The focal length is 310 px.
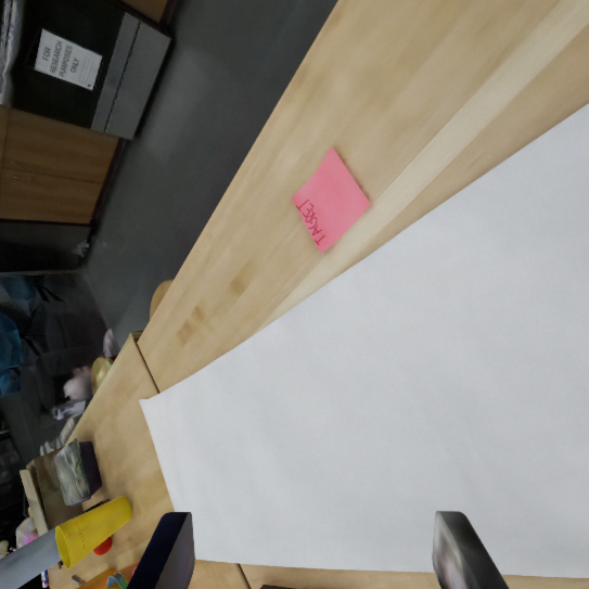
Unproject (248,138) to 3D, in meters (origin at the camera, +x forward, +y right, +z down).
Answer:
(1.730, -0.251, -0.864)

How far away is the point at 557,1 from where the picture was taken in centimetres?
21.0

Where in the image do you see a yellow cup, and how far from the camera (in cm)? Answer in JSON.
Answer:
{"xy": [81, 535], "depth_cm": 67.0}

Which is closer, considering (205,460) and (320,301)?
(320,301)

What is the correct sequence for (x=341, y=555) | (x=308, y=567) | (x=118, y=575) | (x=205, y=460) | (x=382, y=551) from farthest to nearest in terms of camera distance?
(x=118, y=575) → (x=205, y=460) → (x=308, y=567) → (x=341, y=555) → (x=382, y=551)

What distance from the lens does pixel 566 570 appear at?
243 mm

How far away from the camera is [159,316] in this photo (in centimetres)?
58.0

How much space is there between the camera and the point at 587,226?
210 mm

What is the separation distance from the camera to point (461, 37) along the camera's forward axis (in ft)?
0.81

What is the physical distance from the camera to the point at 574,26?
20.6cm

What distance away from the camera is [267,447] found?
43.6cm

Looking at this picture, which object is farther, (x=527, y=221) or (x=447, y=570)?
(x=527, y=221)

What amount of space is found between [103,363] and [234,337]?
1.39 metres

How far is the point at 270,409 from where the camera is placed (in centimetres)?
42.3

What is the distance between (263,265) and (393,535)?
13.08 inches

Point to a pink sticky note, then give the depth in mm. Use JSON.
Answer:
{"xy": [341, 205], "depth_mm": 329}

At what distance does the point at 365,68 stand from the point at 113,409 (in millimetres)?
835

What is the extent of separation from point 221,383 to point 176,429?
18.1 cm

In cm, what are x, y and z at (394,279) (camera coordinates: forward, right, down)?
(29.8, 9.5, -1.5)
